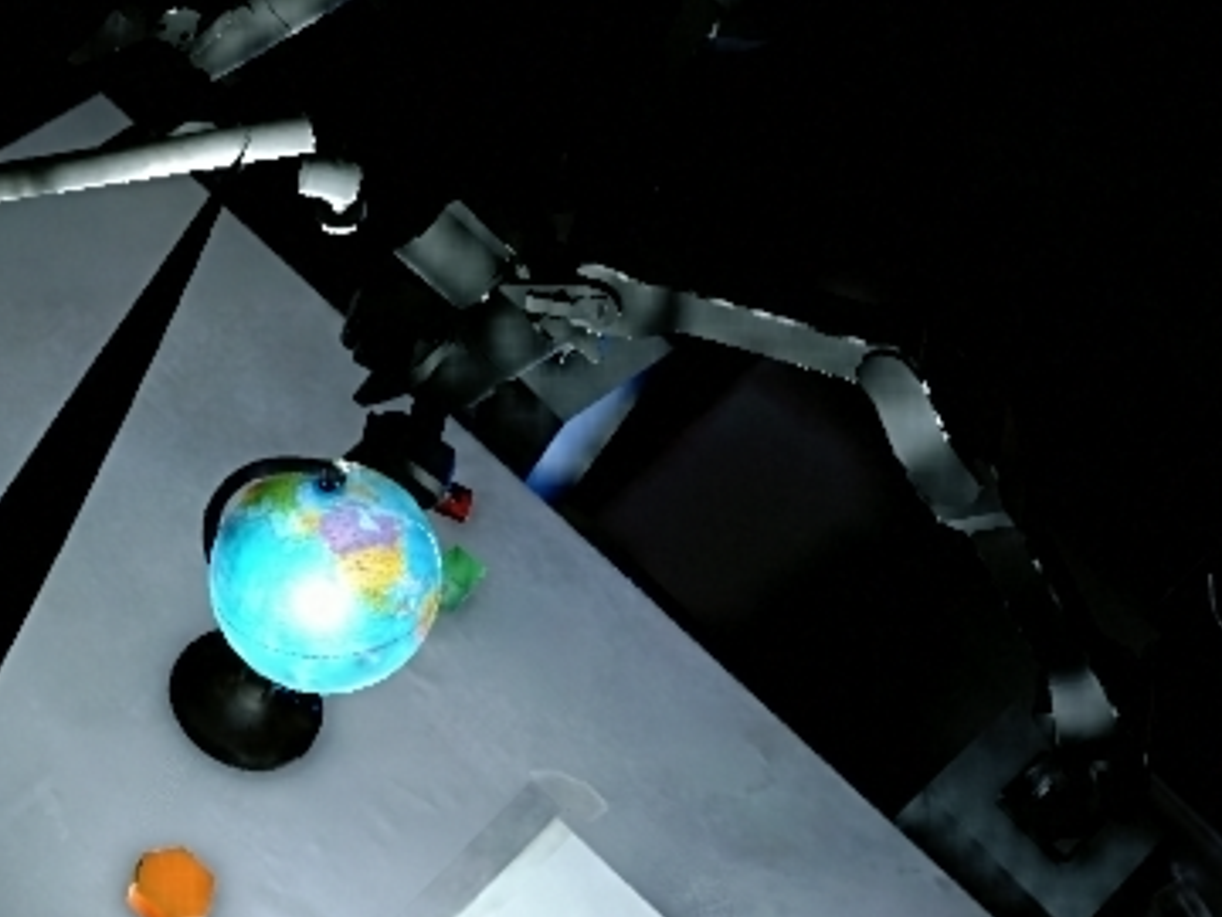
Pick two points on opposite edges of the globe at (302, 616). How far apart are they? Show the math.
Real size ≈ 12.6 cm
Endpoints: (211, 597), (420, 642)
Size in pixels = √((420 - 211)² + (642 - 597)²) = 214 px
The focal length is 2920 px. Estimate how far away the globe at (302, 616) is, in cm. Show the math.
Distance = focal length × real size / size in pixels = 2920 × 12.6 / 214 = 171.9 cm
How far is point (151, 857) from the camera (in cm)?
173.8
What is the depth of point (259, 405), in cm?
201.9
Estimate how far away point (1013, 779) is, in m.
2.065
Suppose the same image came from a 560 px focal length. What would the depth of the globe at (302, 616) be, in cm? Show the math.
Distance = focal length × real size / size in pixels = 560 × 12.6 / 214 = 33.0 cm
